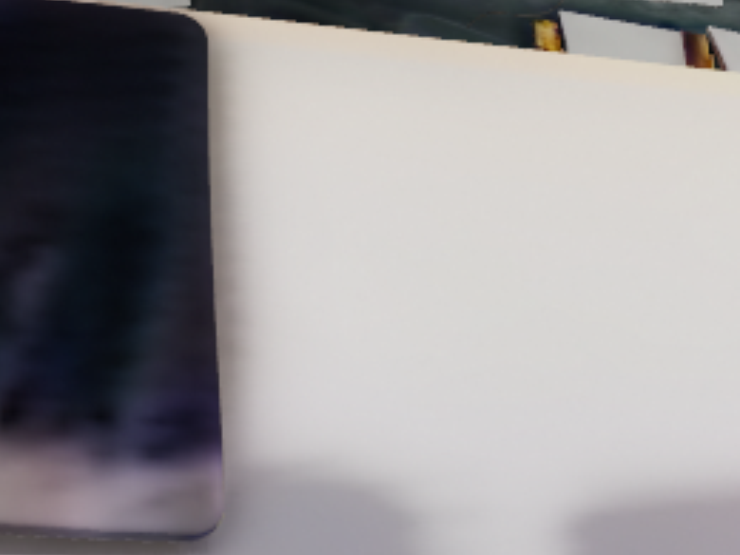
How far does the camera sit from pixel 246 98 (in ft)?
2.469

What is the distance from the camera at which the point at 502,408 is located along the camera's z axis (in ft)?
2.419

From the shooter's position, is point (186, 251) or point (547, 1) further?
point (547, 1)

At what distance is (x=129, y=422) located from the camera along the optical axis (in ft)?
2.284

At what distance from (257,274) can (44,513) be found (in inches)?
3.50

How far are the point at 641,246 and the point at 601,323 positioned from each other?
27mm

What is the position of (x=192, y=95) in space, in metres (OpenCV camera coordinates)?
(-0.044, -0.045, 0.736)

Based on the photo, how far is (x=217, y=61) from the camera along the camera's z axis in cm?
75.4

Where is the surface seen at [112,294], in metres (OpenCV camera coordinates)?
(-0.062, 0.004, 0.708)

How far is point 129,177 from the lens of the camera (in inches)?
28.41

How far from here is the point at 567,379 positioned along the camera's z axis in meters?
0.746

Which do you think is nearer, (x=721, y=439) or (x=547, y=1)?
(x=721, y=439)

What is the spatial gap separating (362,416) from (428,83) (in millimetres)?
98

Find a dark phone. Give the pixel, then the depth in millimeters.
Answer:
[86,237], 712 millimeters

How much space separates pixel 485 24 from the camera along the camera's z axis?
1.246 m

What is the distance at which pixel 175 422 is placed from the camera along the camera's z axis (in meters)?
0.700

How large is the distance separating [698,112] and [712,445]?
9.7 cm
